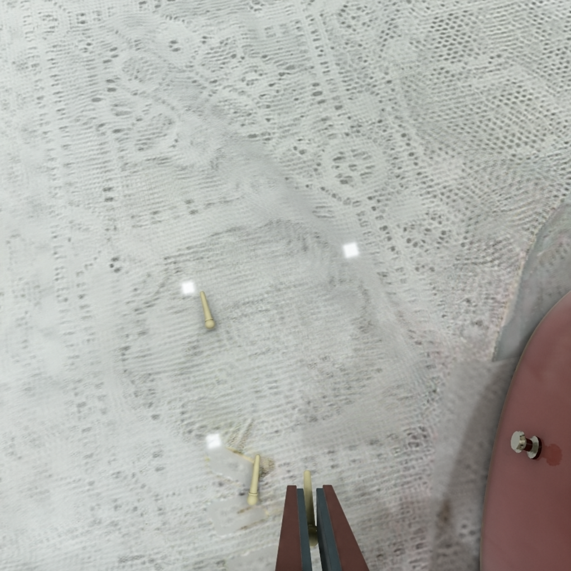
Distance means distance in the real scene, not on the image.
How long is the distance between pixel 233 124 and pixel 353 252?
154 mm

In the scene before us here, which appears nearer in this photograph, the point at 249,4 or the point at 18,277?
the point at 18,277

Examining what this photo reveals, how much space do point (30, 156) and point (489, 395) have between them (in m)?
0.414

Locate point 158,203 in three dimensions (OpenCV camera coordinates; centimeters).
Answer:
(-10.5, -6.8, 27.6)

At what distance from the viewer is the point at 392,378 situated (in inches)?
9.60

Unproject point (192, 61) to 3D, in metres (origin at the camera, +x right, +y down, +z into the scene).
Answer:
(-0.086, -0.207, 0.308)

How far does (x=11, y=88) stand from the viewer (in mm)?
302

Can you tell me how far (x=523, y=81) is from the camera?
30.2 centimetres

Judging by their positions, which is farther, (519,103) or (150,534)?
(519,103)

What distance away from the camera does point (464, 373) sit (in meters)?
0.244

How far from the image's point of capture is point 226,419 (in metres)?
0.238

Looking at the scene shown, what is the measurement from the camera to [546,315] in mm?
247

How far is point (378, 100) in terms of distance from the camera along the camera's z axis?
298 millimetres

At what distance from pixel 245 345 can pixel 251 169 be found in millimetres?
146

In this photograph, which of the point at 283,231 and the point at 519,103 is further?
the point at 519,103

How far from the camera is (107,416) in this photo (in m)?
0.238

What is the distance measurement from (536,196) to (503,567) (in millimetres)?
262
